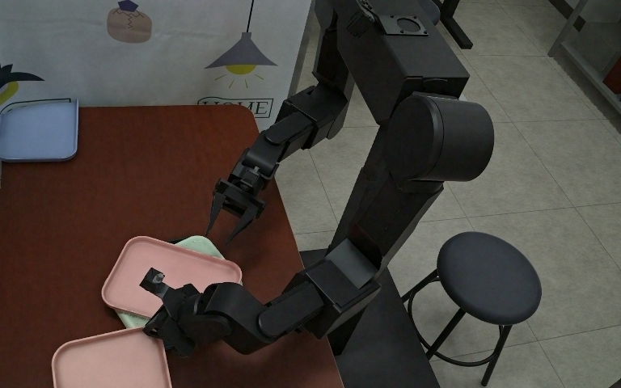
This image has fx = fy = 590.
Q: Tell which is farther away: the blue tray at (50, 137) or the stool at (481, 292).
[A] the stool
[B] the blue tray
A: A
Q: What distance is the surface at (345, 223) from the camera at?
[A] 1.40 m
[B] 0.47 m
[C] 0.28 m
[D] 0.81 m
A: A
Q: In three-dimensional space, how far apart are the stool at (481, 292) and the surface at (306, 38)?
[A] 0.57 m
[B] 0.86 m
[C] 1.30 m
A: B
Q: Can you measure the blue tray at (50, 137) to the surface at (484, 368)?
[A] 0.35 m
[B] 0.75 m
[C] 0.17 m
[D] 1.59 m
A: D
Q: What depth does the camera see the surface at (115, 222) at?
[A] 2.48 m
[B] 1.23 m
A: B
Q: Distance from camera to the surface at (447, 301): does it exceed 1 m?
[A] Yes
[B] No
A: A
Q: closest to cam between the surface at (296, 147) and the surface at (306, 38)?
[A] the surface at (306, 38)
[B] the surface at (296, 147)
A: B
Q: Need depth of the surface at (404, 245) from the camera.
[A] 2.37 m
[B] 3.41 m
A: A
